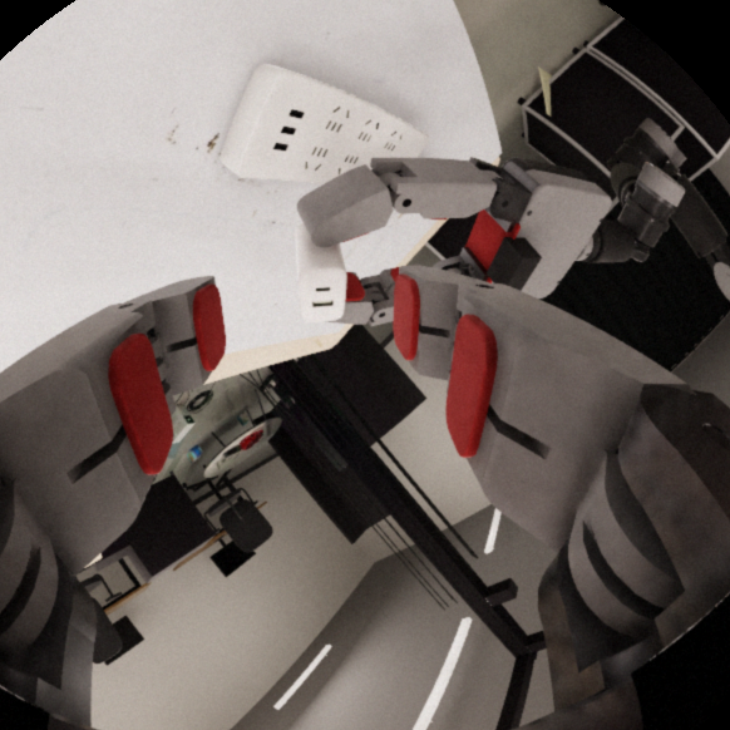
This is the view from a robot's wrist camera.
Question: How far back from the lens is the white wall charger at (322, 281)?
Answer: ~18.8 centimeters.

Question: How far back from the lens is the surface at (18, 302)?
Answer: ~14.0 centimeters.

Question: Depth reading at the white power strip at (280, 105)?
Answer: ~17.0 centimeters.

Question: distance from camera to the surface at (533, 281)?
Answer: ~29.8 centimeters.

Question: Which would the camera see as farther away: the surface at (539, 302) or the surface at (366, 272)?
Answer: The surface at (366, 272).

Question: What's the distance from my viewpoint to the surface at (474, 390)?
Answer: ~6.6 centimeters.

